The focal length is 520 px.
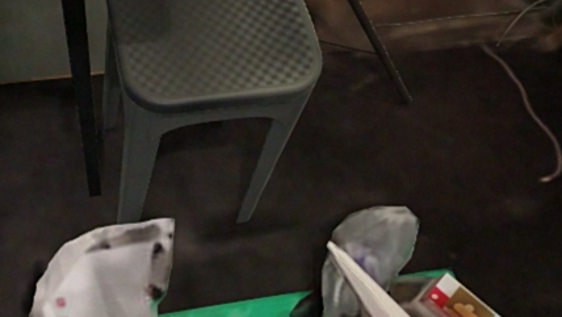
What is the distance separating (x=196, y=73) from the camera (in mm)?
676

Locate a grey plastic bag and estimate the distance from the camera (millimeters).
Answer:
[391,233], 944 millimeters

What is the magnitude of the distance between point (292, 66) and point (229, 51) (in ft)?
0.28

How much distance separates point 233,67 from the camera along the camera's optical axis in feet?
2.28

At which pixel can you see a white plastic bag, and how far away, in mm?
[93, 272], 792 mm

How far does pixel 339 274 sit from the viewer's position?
0.94 meters

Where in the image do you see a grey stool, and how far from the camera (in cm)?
[158, 19], 70.4 cm

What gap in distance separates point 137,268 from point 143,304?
0.236ft

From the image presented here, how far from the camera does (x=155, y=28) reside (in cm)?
69.5

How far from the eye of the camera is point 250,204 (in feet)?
3.28

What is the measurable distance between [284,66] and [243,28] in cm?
7.9

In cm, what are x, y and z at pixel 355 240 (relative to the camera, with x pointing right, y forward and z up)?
(12.0, 93.6, -14.3)

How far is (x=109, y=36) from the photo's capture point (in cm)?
79.3

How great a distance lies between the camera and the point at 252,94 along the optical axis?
2.244 feet

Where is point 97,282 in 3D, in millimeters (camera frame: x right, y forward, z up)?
(-300, 793, -201)

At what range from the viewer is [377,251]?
93.6 centimetres
